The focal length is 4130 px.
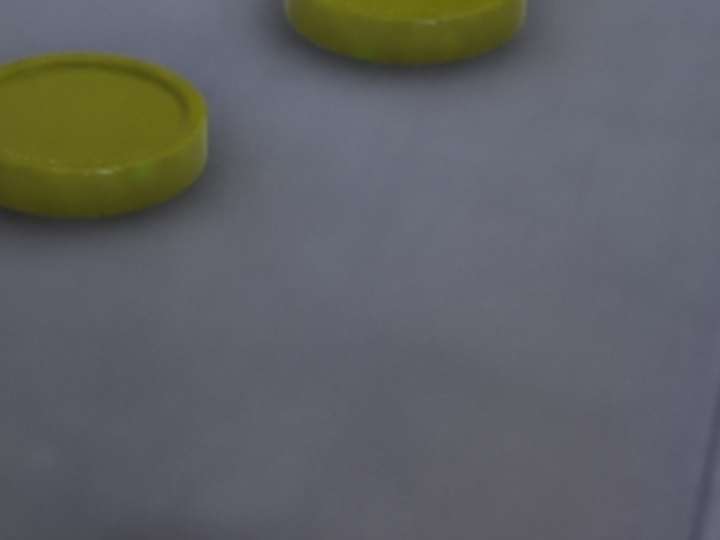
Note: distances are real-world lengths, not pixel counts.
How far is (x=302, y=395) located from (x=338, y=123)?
0.07 m

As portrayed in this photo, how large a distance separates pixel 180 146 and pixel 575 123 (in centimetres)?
5.4

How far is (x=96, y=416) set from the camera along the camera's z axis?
1.509 feet

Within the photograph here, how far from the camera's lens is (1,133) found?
1.656 feet

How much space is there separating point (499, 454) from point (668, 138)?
79 millimetres

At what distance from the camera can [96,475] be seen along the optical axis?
1.474 ft

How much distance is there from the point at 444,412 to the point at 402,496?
0.72 inches

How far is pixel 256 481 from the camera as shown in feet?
1.47

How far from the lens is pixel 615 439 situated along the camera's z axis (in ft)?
1.50

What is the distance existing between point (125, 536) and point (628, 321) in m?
0.07

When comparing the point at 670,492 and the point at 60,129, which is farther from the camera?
the point at 60,129

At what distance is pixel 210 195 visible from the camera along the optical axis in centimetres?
50.5

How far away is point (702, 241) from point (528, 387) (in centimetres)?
4.1

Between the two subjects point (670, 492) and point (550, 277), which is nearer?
point (670, 492)

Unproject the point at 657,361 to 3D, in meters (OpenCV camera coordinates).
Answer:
(0.034, 0.010, 0.473)

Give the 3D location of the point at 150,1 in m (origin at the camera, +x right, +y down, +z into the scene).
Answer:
(-0.028, -0.036, 0.551)

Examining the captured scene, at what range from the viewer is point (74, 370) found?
1.537ft

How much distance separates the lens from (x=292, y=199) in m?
0.51

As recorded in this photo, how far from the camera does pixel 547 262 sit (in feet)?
1.62

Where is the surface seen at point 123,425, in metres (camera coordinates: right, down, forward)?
(-0.026, 0.017, 0.459)
